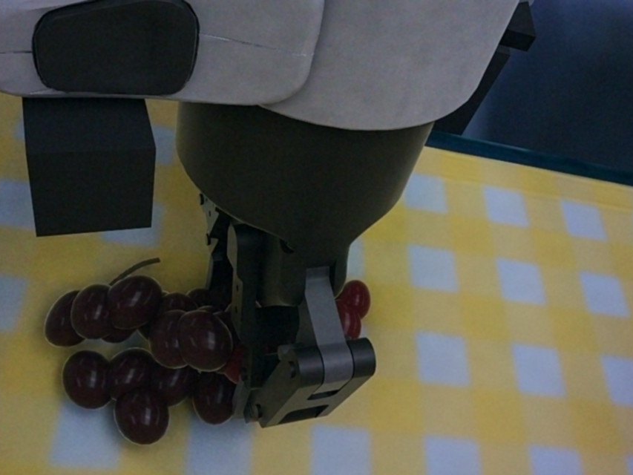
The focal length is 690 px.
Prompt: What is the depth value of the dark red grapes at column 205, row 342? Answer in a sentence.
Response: The dark red grapes at column 205, row 342 have a depth from the camera of 10.0 in.

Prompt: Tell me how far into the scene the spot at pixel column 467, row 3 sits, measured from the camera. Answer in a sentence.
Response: The z-distance from the camera to the spot at pixel column 467, row 3 is 5.5 in.

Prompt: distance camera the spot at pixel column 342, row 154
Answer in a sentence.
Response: The range from the camera to the spot at pixel column 342, row 154 is 6.8 in.

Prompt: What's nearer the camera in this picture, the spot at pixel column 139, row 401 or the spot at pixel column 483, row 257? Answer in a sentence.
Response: Of the two, the spot at pixel column 139, row 401 and the spot at pixel column 483, row 257, the one nearest the camera is the spot at pixel column 139, row 401.

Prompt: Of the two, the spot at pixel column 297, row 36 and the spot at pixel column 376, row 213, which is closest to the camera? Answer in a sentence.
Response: The spot at pixel column 297, row 36 and the spot at pixel column 376, row 213 differ in depth, and the closer of them is the spot at pixel column 297, row 36.

